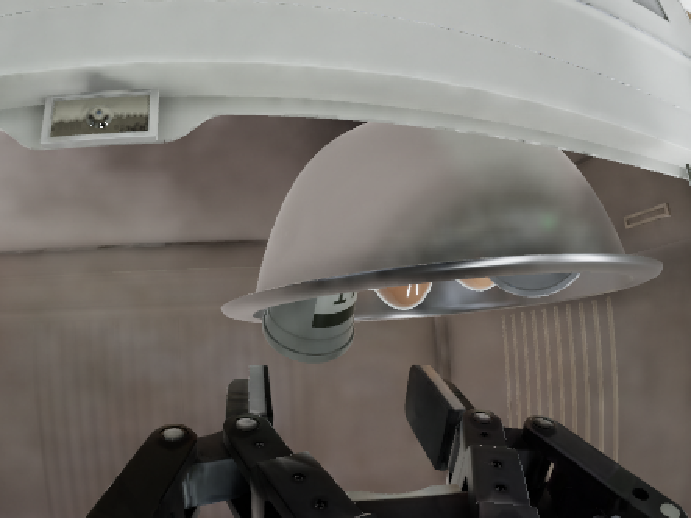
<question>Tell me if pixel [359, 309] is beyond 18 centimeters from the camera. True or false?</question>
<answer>true</answer>
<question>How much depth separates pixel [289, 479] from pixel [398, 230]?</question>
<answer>around 5.0 centimeters</answer>
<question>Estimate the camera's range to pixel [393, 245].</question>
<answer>around 13.2 centimeters</answer>
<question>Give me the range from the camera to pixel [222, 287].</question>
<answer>around 34.9 centimeters</answer>
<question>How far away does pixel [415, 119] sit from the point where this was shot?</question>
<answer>around 10.2 centimeters</answer>
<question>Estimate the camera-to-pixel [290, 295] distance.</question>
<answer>around 13.2 centimeters</answer>
